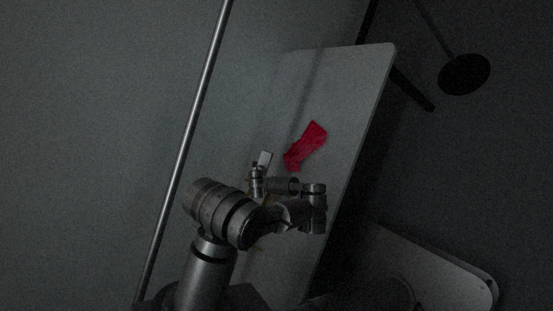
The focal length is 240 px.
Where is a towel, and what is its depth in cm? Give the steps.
Pixel: (313, 140)
Endpoints: (286, 170), (321, 127)
Size in pixels = sqrt((321 - 286)^2 + (170 - 127)^2) = 55 px
Actual size: about 31.1 cm
Distance from the camera = focal length * actual size / size in pixels = 240 * 31.1 / 55 = 135.7 cm
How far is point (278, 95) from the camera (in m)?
1.61
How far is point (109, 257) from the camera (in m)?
1.36
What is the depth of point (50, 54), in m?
1.00
